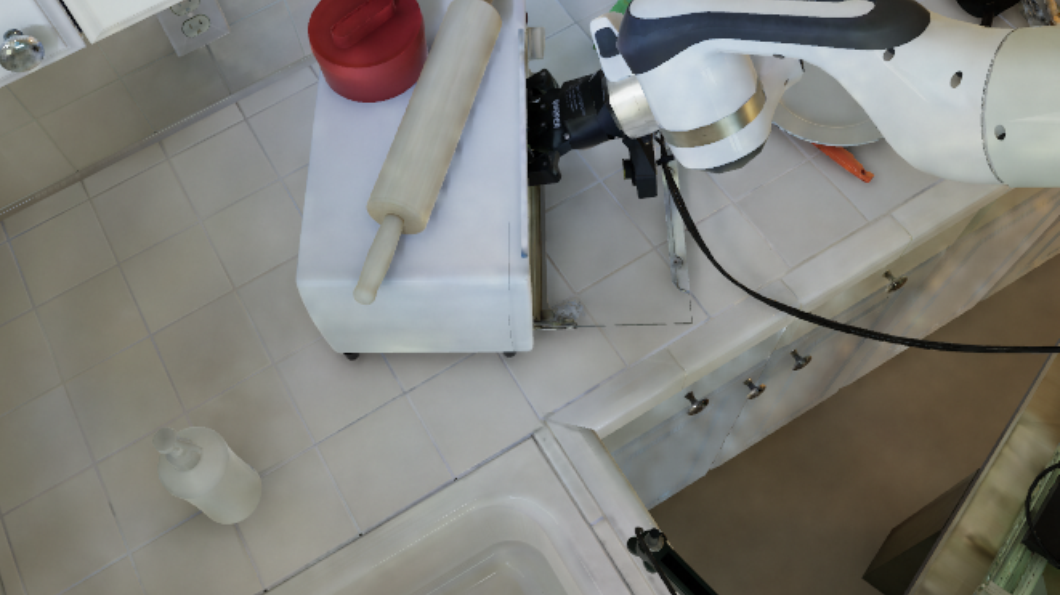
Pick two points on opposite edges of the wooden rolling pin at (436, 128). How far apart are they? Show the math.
Real size ≈ 6.0 cm
Edges: (402, 115), (460, 138)
Apparent size = √((460 − 402)² + (138 − 115)²) = 62 px
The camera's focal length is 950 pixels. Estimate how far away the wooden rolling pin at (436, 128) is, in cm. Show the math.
Distance from the camera = focal length × real size ÷ apparent size = 950 × 6.0 ÷ 62 = 91.9 cm
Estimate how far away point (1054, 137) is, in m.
0.609
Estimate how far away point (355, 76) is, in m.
0.958
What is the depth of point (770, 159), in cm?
115.3
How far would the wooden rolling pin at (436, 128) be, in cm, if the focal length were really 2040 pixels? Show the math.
Distance from the camera = focal length × real size ÷ apparent size = 2040 × 6.0 ÷ 62 = 197.4 cm
